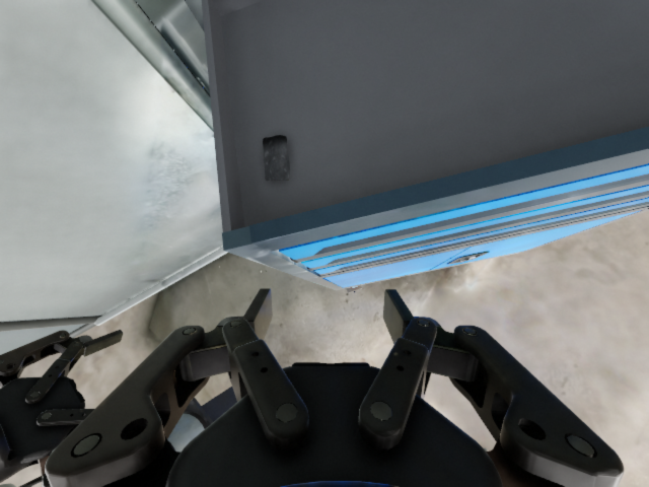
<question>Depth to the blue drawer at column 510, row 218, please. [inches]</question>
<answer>About 14.8 inches.</answer>
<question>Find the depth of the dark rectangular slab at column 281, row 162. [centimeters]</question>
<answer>About 31.0 centimeters.</answer>
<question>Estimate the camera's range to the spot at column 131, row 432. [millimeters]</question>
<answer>About 69 millimeters.</answer>
